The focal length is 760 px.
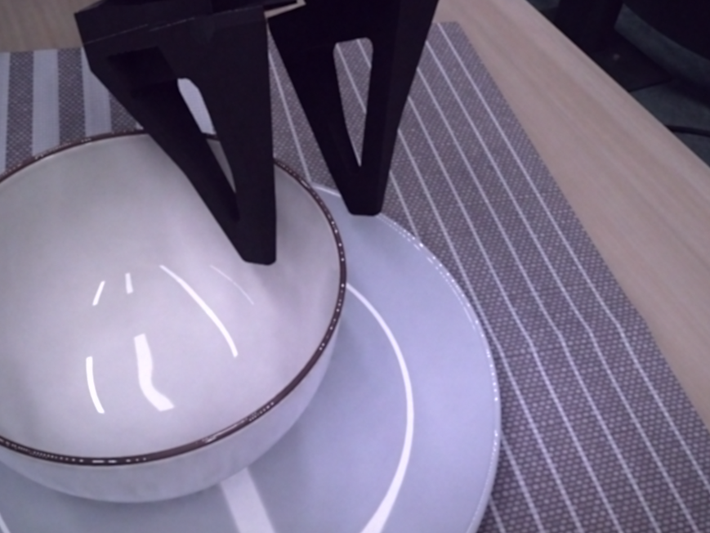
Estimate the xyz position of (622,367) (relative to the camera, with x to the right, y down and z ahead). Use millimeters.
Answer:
(103, 39, 292)

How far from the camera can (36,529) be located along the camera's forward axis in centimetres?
22.8

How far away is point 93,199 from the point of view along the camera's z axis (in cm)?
25.6

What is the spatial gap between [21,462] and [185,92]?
9.32 inches

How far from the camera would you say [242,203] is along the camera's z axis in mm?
222

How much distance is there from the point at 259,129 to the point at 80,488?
101mm

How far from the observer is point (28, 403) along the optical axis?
0.234 m

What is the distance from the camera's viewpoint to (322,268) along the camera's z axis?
0.774ft

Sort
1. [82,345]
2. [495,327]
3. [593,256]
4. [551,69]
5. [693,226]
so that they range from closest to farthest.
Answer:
[82,345], [495,327], [593,256], [693,226], [551,69]

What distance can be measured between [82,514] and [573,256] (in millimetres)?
216

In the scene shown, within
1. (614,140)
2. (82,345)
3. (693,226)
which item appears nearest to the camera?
(82,345)

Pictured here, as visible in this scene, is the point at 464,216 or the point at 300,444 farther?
the point at 464,216

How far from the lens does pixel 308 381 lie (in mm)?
198

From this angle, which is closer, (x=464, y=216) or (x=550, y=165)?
(x=464, y=216)

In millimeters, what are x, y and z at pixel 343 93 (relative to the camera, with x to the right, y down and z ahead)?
(-6, -88, 388)

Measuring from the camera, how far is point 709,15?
1.302 m

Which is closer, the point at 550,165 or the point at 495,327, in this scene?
the point at 495,327

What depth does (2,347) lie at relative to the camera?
9.28 inches

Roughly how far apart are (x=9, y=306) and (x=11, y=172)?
0.042 meters

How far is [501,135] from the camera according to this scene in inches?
14.86

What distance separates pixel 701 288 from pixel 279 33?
0.676 ft

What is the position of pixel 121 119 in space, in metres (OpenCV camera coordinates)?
(-0.110, -0.069, 0.360)

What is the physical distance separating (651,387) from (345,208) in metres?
0.137
